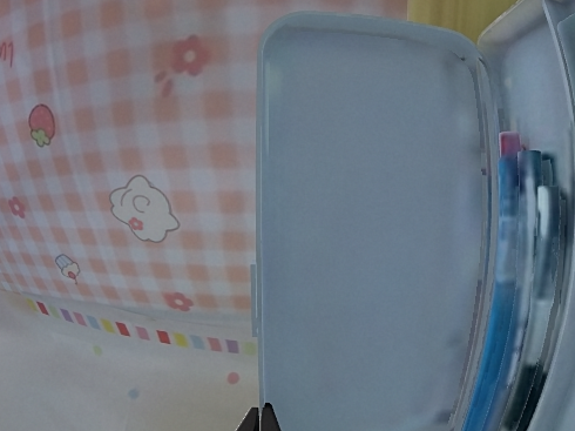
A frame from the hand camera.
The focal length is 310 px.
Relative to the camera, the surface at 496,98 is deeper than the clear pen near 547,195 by 1in.
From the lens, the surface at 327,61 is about 4in away.
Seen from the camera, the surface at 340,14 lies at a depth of 4in.
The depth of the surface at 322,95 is 4in.
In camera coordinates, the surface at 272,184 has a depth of 4in.
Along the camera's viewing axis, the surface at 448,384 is 5in out.
